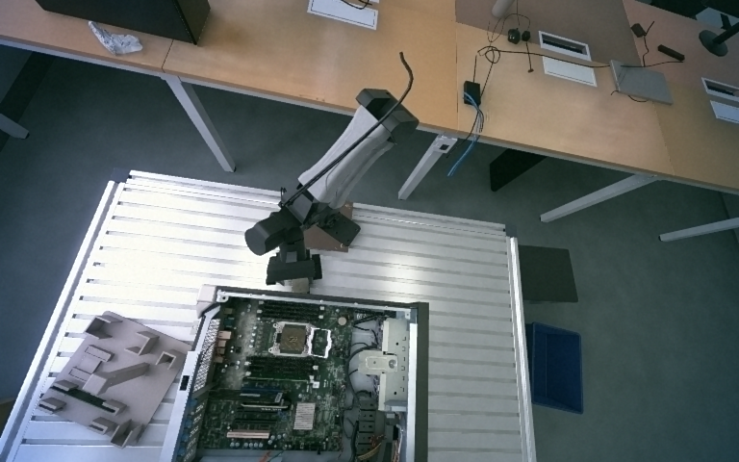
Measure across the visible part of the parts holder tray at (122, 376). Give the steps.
Physical size: about 21.8 cm
Edges: (74, 353), (160, 404)
Apparent size = sqrt((160 - 74)^2 + (404 - 353)^2) = 100 px
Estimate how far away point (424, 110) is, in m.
1.049
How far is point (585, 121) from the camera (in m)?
1.206
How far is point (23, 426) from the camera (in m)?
0.542
